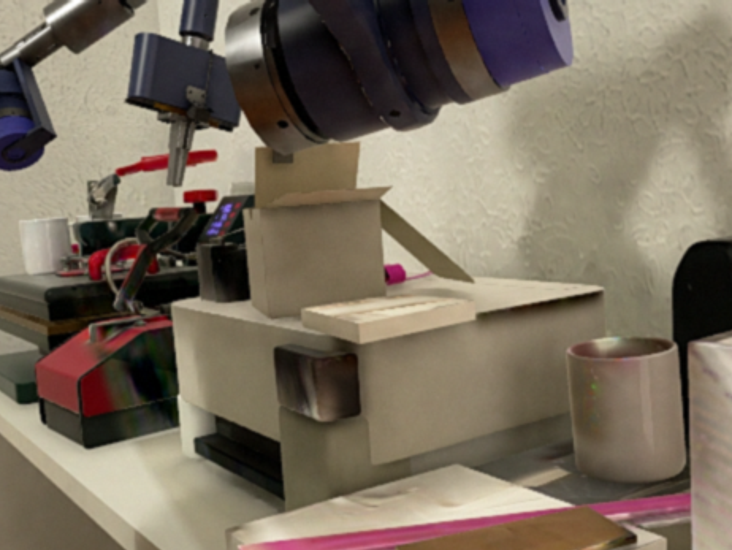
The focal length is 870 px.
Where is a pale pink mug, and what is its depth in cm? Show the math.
Position in the image: (620, 417)
Opposite edges: (572, 414), (682, 405)
Apparent span = √((682 − 572)² + (414 − 405)²) = 110 px
Physical span ≈ 8.0 cm
Depth = focal length × physical span ÷ apparent span = 870 × 8.0 ÷ 110 = 63.3 cm
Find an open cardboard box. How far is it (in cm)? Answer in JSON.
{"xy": [320, 246], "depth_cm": 78.3}
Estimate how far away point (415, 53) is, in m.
0.364
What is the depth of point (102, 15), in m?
1.133
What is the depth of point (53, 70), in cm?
179.4
